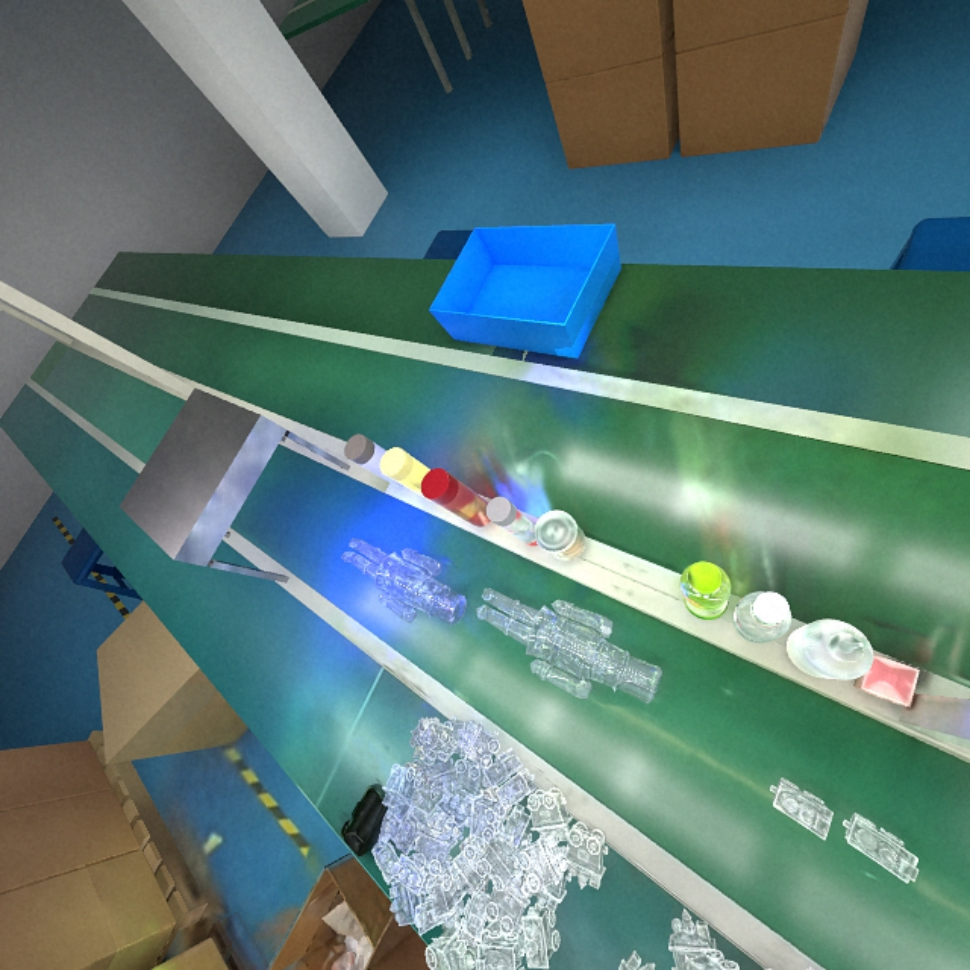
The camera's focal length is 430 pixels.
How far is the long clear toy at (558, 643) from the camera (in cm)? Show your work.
Actual size ≈ 32.4 cm
Edge pixels: (476, 610), (659, 685)
Size in the image = √((659 − 476)² + (685 − 610)²) = 198 px
Distance from the camera = focal length × actual size ÷ size in the image = 430 × 32.4 ÷ 198 = 70.4 cm
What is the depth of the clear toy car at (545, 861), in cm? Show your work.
Actual size ≈ 6.2 cm
Edge pixels: (524, 864), (566, 860)
Size in the image = √((566 − 524)² + (864 − 860)²) = 42 px
Distance from the camera = focal length × actual size ÷ size in the image = 430 × 6.2 ÷ 42 = 63.5 cm
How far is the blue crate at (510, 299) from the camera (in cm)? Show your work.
Actual size ≈ 41.4 cm
Edge pixels: (451, 269), (609, 293)
Size in the image = √((609 − 451)² + (293 − 269)²) = 160 px
Distance from the camera = focal length × actual size ÷ size in the image = 430 × 41.4 ÷ 160 = 111.3 cm
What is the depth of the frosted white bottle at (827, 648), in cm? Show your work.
Actual size ≈ 11.1 cm
Edge pixels: (786, 645), (872, 652)
Size in the image = √((872 − 786)² + (652 − 645)²) = 86 px
Distance from the camera = focal length × actual size ÷ size in the image = 430 × 11.1 ÷ 86 = 55.5 cm
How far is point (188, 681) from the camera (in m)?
1.520
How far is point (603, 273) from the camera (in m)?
0.959
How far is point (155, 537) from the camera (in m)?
0.952
